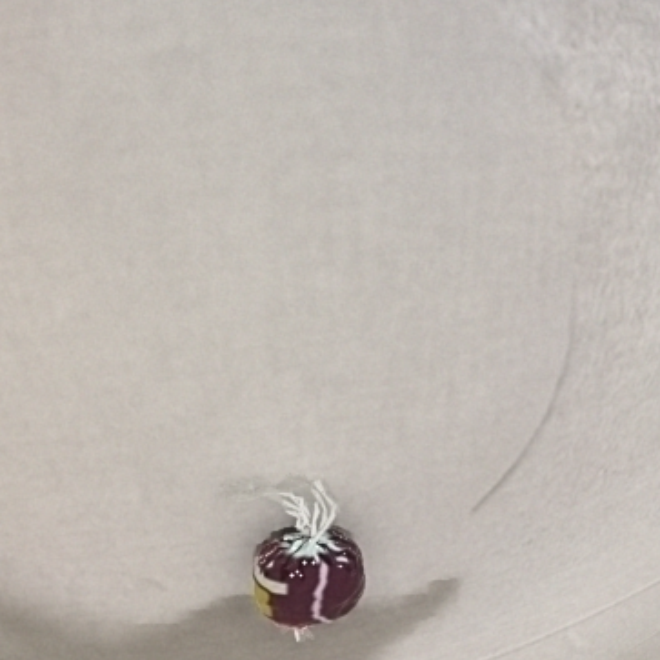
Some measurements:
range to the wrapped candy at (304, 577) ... 4 in
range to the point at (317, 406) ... 4 in
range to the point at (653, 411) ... 5 in
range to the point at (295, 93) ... 3 in
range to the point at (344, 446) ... 4 in
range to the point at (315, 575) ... 4 in
